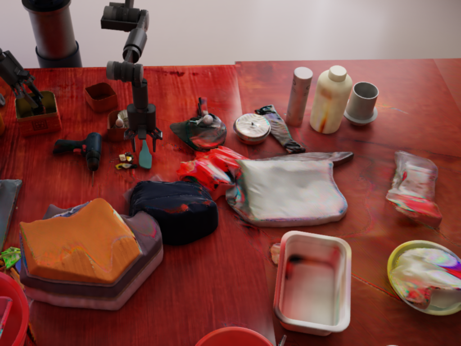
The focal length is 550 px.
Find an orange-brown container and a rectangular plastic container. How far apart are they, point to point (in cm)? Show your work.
Orange-brown container: at (97, 96), depth: about 218.6 cm
Rectangular plastic container: at (307, 274), depth: about 171.9 cm
Difference in the image plane: about 98.5 cm
Depth difference = 218.6 - 171.9 = 46.7 cm
Distance = sqrt(difference in the image plane^2 + depth difference^2) = sqrt(98.5^2 + 46.7^2) = 109.0 cm
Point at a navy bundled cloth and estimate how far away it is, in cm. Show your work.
Location: (182, 206)
Edge pixels: (128, 213), (218, 213)
Size in pixels = 218 - 128 = 90 px
True size: about 29.0 cm
Distance from the camera = focal length * true size / size in pixels = 550 * 29.0 / 90 = 177.2 cm
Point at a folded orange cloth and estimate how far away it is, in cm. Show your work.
Location: (73, 249)
Edge pixels: (27, 264), (128, 233)
Size in pixels = sqrt((128 - 27)^2 + (264 - 233)^2) = 106 px
True size: about 28.3 cm
Distance from the camera = focal length * true size / size in pixels = 550 * 28.3 / 106 = 146.8 cm
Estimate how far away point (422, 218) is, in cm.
183.6
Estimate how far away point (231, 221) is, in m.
1.835
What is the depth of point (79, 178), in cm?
191.6
